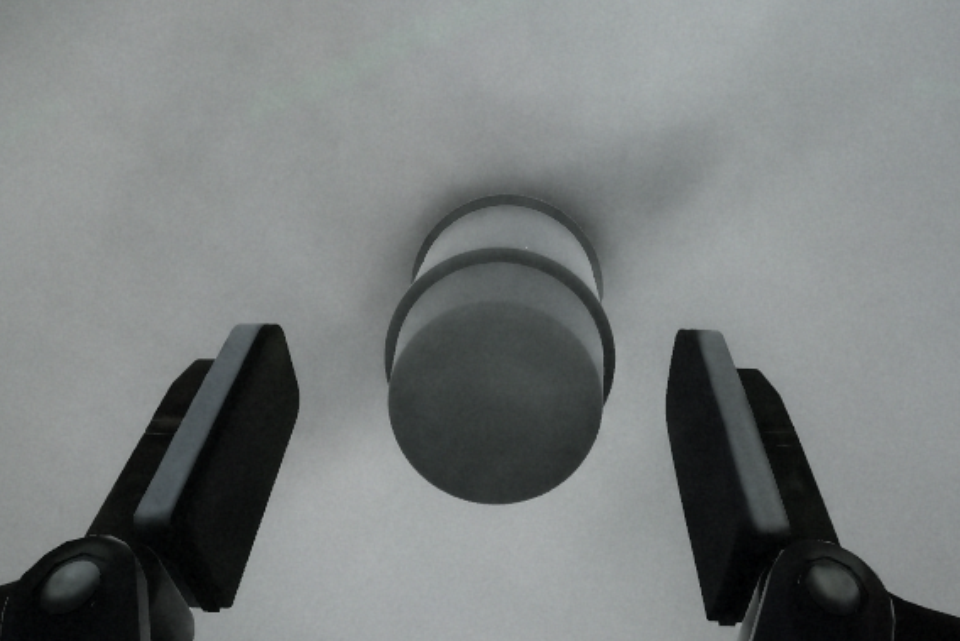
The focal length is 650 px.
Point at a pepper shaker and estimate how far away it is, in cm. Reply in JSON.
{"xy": [534, 349], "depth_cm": 8.4}
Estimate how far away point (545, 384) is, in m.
0.09
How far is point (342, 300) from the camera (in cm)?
15.6
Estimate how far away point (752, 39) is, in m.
0.14
